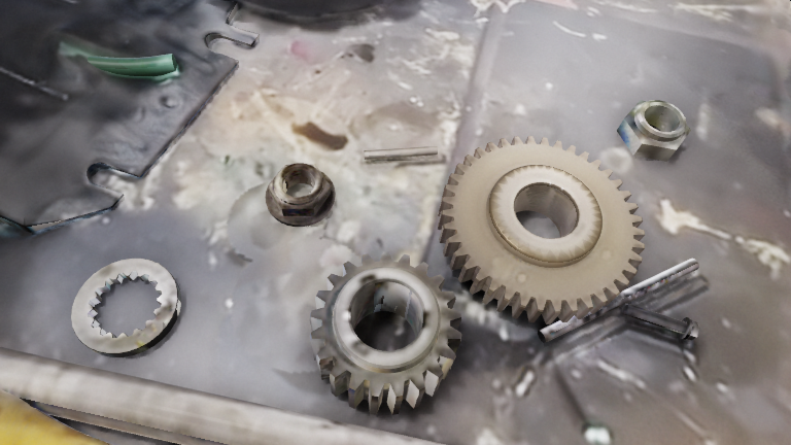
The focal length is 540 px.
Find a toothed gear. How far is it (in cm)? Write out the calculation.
Location: (508, 189)
Opposite edges: (447, 184), (633, 277)
Size in the image = sqrt((633 - 447)**2 + (277 - 184)**2) = 208 px
Real size ~ 5.9 cm
Depth = focal length * real size / size in the image = 540 * 5.9 / 208 = 15.3 cm
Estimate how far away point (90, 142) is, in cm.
17.2
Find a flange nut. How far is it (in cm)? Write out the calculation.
Location: (308, 212)
Opposite edges: (276, 174), (324, 218)
Size in the image = sqrt((324 - 276)**2 + (218 - 174)**2) = 65 px
Real size ~ 2.0 cm
Depth = focal length * real size / size in the image = 540 * 2.0 / 65 = 16.6 cm
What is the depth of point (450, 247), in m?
0.15
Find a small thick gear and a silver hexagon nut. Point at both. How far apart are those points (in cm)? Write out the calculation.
Small thick gear: at (366, 289), depth ~ 13.5 cm
Silver hexagon nut: at (667, 121), depth ~ 18.9 cm
Gap in the image plane ~ 11.6 cm
Depth gap = 18.9 - 13.5 = 5.4 cm
Distance = sqrt(gap in the image plane**2 + depth gap**2) = sqrt(11.6**2 + 5.4**2) = 12.8 cm
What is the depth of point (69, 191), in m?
0.17
